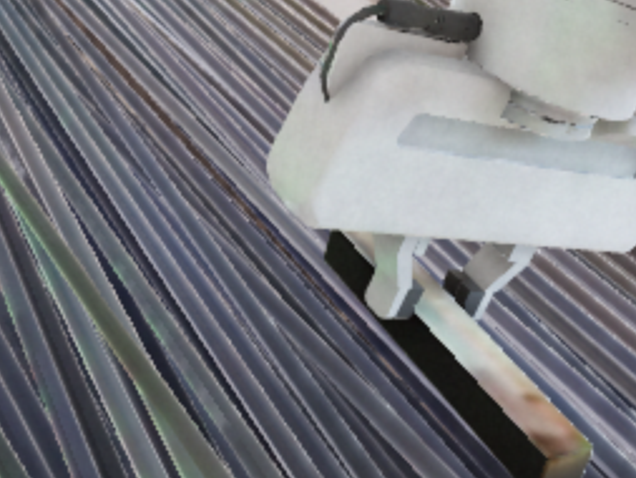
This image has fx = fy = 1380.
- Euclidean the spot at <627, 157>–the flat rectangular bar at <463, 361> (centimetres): 11.9
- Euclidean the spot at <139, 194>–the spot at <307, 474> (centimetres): 23.1
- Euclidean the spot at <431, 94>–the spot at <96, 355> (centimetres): 19.6
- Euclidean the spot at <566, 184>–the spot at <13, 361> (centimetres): 26.2
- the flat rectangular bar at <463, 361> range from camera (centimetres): 56.9
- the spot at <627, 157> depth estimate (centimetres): 59.8
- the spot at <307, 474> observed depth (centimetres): 54.9
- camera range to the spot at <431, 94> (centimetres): 51.4
